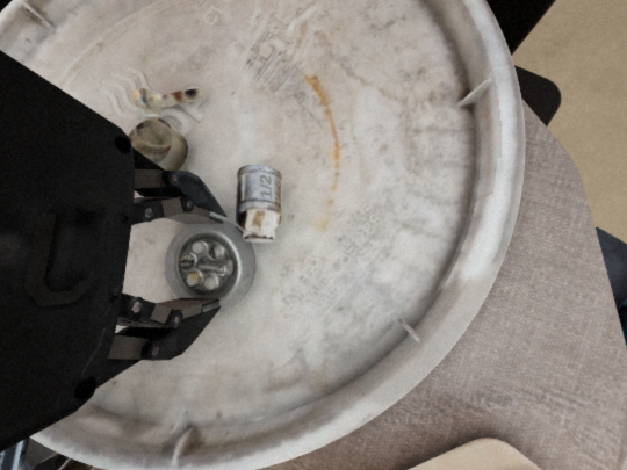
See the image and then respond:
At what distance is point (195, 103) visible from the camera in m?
0.187

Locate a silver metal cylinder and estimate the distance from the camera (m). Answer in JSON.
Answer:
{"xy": [251, 216], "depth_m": 0.134}

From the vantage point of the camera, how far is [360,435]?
0.148 m

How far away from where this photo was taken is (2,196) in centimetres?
4.8

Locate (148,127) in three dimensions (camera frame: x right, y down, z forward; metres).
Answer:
(-0.123, -0.082, 0.170)

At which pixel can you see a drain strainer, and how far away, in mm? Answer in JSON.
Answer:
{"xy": [204, 248], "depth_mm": 162}

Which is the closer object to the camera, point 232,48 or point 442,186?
point 442,186

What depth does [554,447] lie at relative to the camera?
12.6 centimetres

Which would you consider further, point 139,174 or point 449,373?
point 449,373

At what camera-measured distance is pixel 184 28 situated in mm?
197

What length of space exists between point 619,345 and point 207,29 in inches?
14.63

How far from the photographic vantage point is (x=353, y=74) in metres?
0.162

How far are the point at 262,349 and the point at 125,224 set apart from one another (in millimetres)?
119

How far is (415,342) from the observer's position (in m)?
0.126

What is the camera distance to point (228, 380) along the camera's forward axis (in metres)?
0.155

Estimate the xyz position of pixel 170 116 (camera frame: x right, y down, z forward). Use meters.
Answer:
(-0.119, -0.100, 0.189)

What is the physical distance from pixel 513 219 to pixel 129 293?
258 mm

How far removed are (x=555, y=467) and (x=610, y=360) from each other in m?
0.071

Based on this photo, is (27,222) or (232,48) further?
(232,48)
